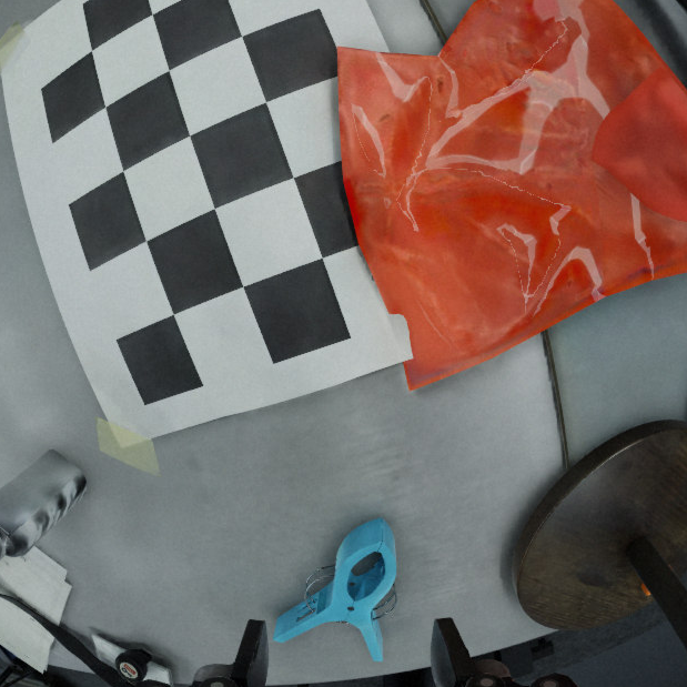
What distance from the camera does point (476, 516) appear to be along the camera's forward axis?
0.747 feet

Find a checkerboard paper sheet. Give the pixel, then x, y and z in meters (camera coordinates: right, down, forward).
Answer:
[142,190], at (-0.101, -0.078, 0.188)

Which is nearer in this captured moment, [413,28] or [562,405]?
[413,28]

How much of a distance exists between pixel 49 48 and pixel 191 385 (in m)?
0.225

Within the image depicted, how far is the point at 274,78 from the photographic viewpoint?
0.172 metres

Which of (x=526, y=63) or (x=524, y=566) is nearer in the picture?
(x=526, y=63)

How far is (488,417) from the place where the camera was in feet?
0.693

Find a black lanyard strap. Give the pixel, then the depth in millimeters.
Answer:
(91, 659), 279 millimeters

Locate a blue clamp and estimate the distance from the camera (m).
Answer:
[352,552], 0.213 m

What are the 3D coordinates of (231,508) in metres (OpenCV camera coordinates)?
(-0.067, 0.099, 0.234)

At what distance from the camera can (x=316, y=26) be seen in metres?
0.164

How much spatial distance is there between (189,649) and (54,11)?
0.483 meters

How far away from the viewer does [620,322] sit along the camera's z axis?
0.188 metres

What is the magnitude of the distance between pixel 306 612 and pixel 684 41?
0.423 m

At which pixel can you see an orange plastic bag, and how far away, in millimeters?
(606, 180), 158 millimeters

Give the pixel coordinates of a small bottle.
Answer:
[41, 508]

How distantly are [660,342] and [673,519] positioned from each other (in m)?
0.122

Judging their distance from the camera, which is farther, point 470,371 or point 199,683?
point 470,371

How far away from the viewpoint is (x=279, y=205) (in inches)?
7.39

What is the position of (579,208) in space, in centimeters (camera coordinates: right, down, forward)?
(10.4, -6.0, 16.1)

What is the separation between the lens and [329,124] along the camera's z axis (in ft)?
0.581

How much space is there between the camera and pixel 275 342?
20.4cm
